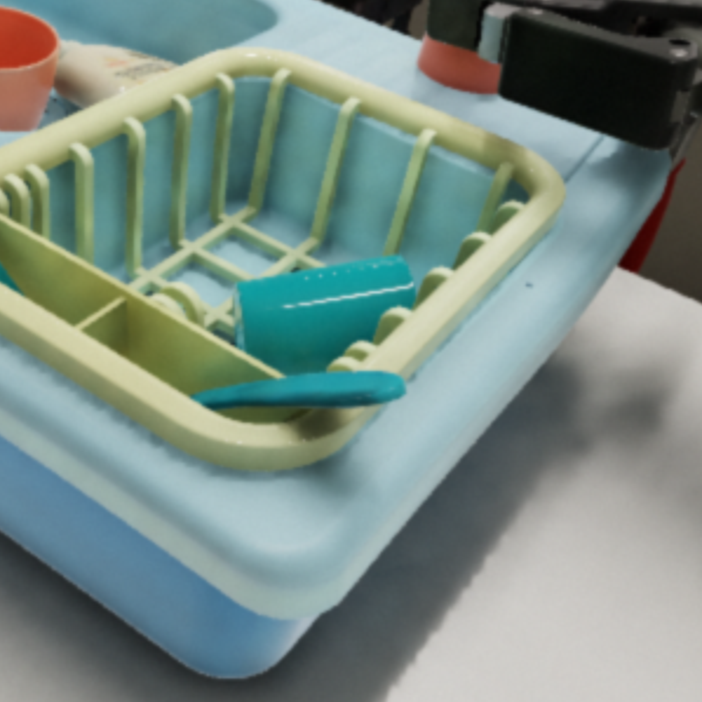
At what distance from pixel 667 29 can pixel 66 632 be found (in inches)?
10.23

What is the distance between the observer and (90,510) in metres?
0.26

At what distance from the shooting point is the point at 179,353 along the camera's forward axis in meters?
0.25

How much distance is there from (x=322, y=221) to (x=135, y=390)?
17.4 cm

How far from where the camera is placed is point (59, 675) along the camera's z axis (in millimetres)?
279

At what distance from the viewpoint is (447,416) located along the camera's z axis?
0.806 ft

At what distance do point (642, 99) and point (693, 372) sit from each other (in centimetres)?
19.0

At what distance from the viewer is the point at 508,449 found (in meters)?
0.39

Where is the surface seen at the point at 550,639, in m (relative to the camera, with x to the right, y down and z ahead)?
(0.062, 0.090, 0.323)

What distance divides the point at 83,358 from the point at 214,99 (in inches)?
6.47

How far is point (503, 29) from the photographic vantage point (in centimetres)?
32.2

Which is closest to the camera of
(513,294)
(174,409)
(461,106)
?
(174,409)

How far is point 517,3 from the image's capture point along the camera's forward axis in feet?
1.08

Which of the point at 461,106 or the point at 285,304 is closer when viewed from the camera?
the point at 285,304

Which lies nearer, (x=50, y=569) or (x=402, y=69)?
(x=50, y=569)

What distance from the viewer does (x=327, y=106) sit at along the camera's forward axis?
1.190 feet

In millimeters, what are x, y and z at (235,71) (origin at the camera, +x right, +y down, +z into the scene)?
(-43, -104, 361)

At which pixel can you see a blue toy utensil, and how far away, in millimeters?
[273,390], 225 millimeters

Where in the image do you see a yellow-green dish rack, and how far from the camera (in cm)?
(73, 320), 26.9 cm
